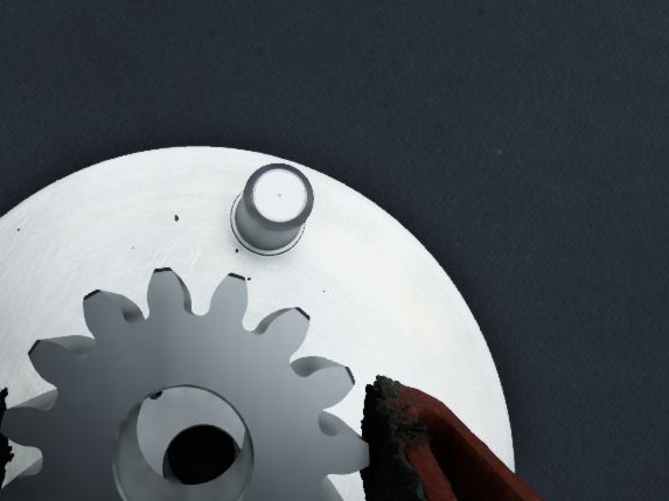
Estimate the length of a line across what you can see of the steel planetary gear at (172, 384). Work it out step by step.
Actual size ≈ 3.4 cm
Opposite edges: (52, 384), (354, 384)
Size in pixels = 354 − 52 = 302 px
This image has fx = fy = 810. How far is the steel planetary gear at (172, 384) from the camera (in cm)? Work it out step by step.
Distance = focal length × actual size / size in pixels = 810 × 3.4 / 302 = 9.1 cm
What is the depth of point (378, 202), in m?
0.20
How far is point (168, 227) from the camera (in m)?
0.18
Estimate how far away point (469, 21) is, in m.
0.21
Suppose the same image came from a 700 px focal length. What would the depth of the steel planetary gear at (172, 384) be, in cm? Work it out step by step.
Distance = focal length × actual size / size in pixels = 700 × 3.4 / 302 = 7.9 cm
